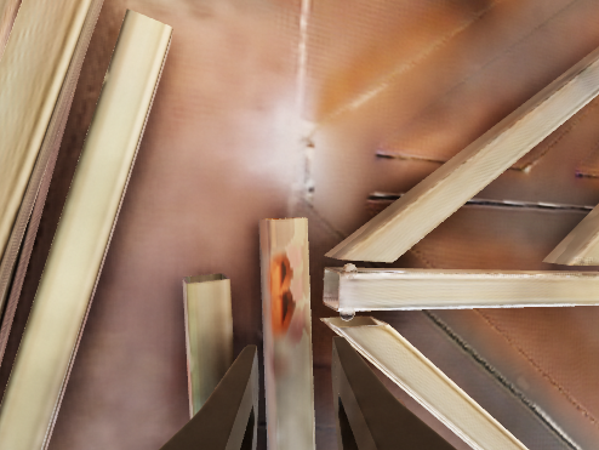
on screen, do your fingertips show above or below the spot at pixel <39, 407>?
In the image, the fingertips are above the spot at pixel <39, 407>.

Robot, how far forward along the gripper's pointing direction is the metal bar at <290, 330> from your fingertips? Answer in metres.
Approximately 0.006 m.

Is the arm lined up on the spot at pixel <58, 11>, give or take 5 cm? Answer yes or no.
No.

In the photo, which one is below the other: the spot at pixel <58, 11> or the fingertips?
The fingertips appear below the spot at pixel <58, 11> in the photo.

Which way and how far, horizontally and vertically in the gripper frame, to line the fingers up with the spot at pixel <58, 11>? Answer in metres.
Move the gripper 0.051 m to the left and 0.087 m up.

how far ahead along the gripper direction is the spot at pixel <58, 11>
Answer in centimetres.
The spot at pixel <58, 11>: 0.9 cm.

